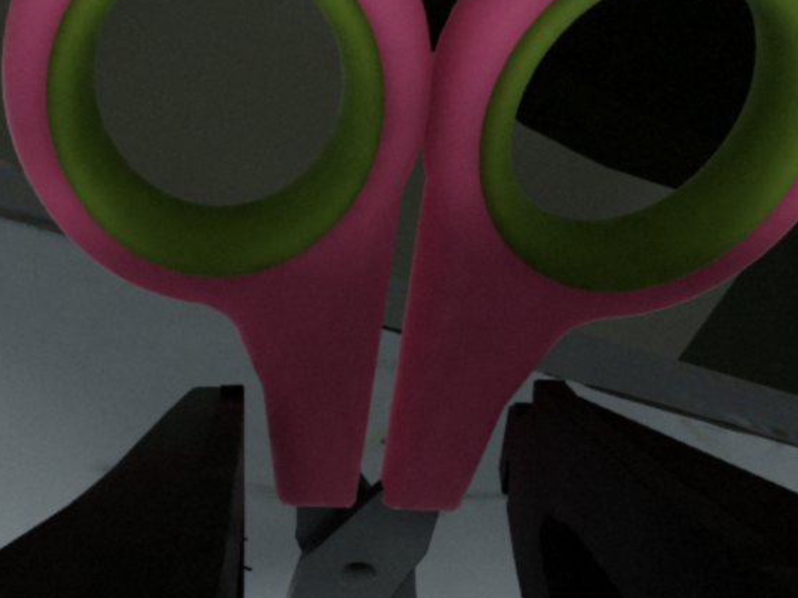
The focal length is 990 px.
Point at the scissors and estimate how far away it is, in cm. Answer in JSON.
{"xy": [296, 290], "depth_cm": 8.0}
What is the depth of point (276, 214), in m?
0.080
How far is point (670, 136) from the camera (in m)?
0.230
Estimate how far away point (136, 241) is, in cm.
7.7
